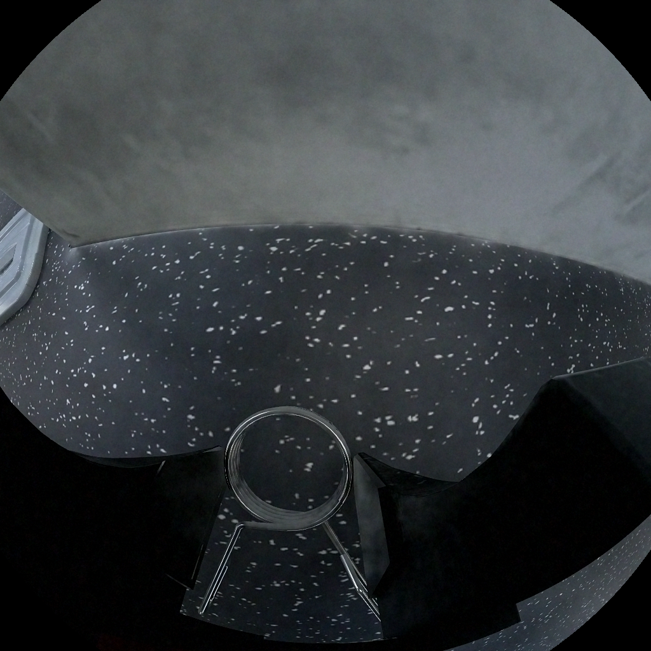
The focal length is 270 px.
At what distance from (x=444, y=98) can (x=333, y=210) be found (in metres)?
0.119

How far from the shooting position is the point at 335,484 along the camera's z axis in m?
0.166

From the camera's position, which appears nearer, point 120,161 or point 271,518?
point 271,518

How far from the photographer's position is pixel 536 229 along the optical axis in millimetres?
185

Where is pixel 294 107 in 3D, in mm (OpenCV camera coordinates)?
(-16, -111, 107)

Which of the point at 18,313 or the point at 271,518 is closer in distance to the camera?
the point at 271,518

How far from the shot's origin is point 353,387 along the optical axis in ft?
0.593

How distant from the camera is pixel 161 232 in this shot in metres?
0.208

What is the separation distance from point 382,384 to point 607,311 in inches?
11.82

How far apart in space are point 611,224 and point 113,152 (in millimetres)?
411

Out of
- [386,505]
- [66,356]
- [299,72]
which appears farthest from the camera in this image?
[66,356]

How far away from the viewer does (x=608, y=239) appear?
16.3 centimetres

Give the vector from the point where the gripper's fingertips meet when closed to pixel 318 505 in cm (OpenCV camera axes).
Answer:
(1.2, 7.0, 5.1)

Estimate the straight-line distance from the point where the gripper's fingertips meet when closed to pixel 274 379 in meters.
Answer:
0.075

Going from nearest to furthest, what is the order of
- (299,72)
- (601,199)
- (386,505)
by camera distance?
(386,505) < (299,72) < (601,199)

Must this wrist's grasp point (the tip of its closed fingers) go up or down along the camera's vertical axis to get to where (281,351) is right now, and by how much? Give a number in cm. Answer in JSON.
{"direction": "up", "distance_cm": 3.7}

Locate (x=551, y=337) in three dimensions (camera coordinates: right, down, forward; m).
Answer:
(0.208, 0.011, 0.190)

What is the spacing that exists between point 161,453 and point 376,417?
165mm

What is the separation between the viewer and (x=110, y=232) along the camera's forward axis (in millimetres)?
202

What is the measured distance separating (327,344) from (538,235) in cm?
22.3

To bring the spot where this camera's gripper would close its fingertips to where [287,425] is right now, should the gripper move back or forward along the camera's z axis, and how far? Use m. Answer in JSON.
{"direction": "forward", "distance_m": 0.064}

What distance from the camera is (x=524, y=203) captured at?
157 mm

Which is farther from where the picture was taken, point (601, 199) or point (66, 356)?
point (66, 356)

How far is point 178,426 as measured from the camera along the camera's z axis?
0.172 m

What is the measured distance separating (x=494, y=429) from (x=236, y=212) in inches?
10.52

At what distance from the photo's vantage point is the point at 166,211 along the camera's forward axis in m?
0.187

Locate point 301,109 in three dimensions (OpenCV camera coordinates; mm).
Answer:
(-13, -111, 109)
